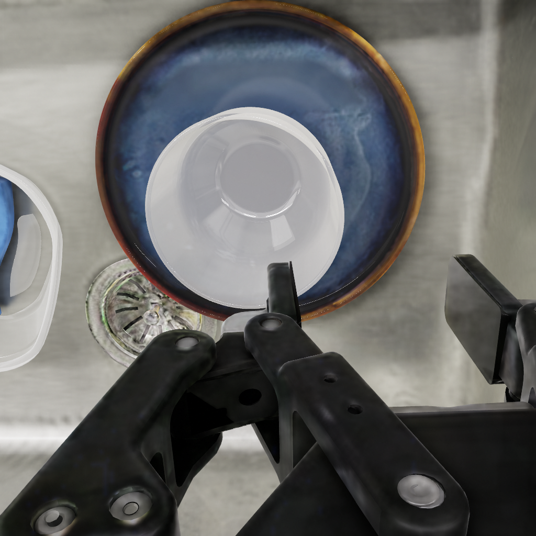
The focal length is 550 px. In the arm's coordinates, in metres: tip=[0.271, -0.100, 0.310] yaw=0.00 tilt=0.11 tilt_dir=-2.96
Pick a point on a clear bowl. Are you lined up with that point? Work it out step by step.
Clear bowl: pixel (238, 160)
Going straight down, the gripper lands at: (340, 143)
Error right in the picture ≈ -0.070 m
Error up in the picture ≈ -0.010 m
Picture right, in the arm's axes = (cos(yaw), sin(yaw)) = (cos(0.00), sin(0.00)) = (1.000, 0.000)
Picture up, in the arm's axes = (-sin(yaw), cos(yaw)) = (0.000, 1.000)
Move = error right × picture right + error up × picture up = -0.070 × (1.000, 0.000) + (-0.010) × (0.000, 1.000) = (-0.070, -0.010) m
Goal = tip + move = (0.271, -0.100) + (-0.070, -0.010) = (0.201, -0.110) m
Length of the move = √((-0.070)² + (-0.010)²) = 0.071 m
Lined up (within 0.02 m)? 0.071 ≥ 0.02, so no
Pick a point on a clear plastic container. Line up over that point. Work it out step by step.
Clear plastic container: pixel (31, 327)
Going straight down, the gripper lands at: (340, 143)
Error right in the picture ≈ -0.243 m
Error up in the picture ≈ -0.142 m
Picture right, in the arm's axes = (cos(yaw), sin(yaw)) = (cos(0.00), sin(0.00)) = (1.000, 0.000)
Picture up, in the arm's axes = (-sin(yaw), cos(yaw)) = (0.000, 1.000)
Move = error right × picture right + error up × picture up = -0.243 × (1.000, 0.000) + (-0.142) × (0.000, 1.000) = (-0.243, -0.142) m
Goal = tip + move = (0.271, -0.100) + (-0.243, -0.142) = (0.028, -0.242) m
Length of the move = √((-0.243)² + (-0.142)²) = 0.281 m
Already lined up (within 0.02 m)? 0.281 ≥ 0.02, so no
